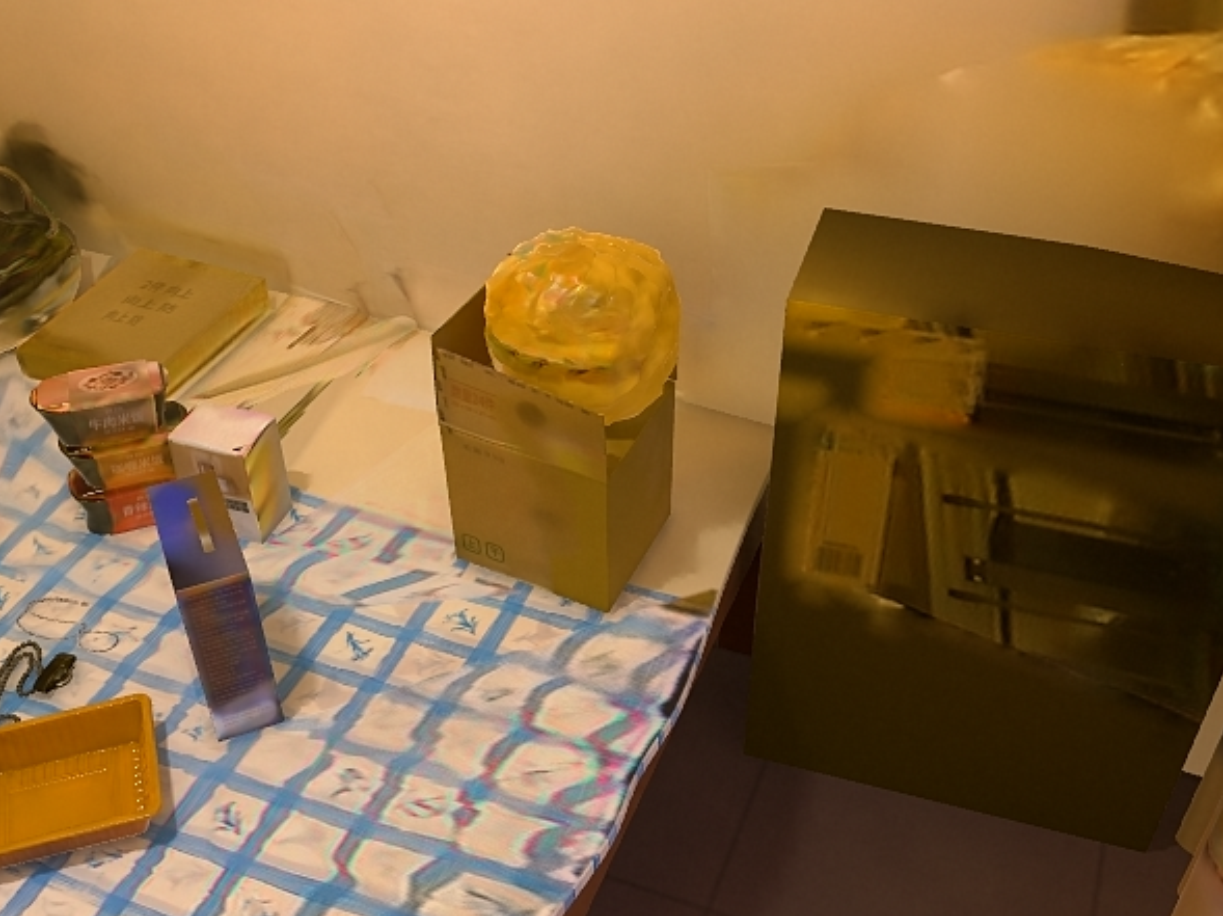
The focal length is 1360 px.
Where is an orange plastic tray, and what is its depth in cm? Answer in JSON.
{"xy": [25, 782], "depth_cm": 185.7}
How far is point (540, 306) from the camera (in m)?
1.842
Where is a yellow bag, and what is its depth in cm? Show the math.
Location: (569, 287)
Opposite edges: (496, 270), (676, 360)
Span in the image = √((676 - 496)² + (360 - 270)²) = 201 px
Physical span ≈ 28.6 cm
Distance = focal length × physical span / span in the image = 1360 × 28.6 / 201 = 193.5 cm
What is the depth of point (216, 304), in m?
2.631
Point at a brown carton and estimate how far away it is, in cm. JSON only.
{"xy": [534, 514], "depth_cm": 202.8}
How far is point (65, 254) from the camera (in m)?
2.695
